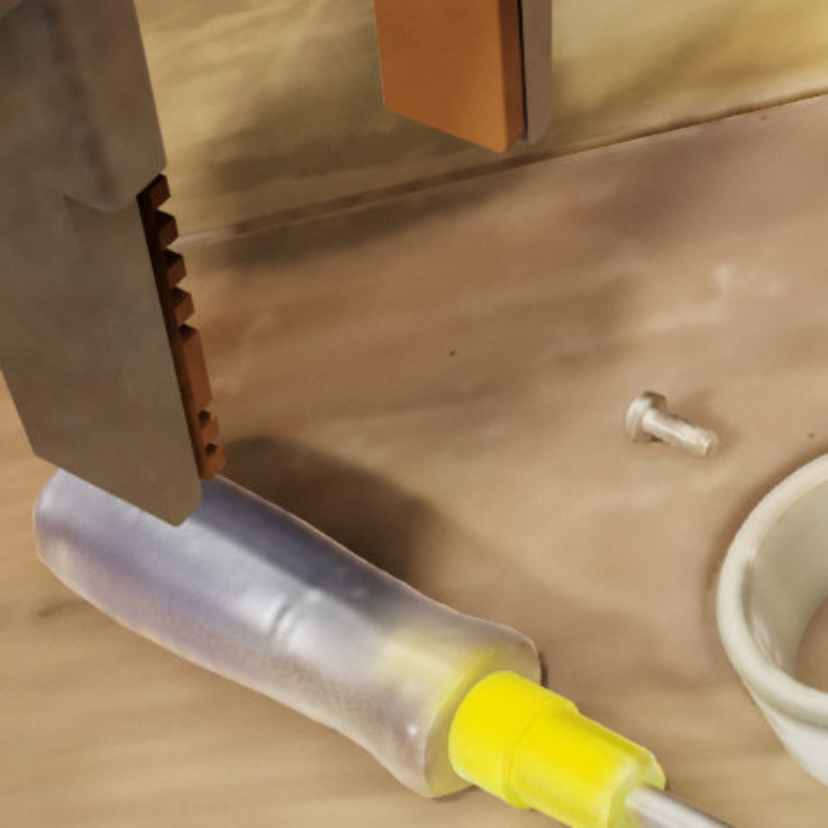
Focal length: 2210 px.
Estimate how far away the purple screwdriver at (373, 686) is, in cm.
29.0
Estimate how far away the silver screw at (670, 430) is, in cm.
28.5
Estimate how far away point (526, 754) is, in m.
0.257
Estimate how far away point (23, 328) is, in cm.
17.2
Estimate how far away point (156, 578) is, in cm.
29.8
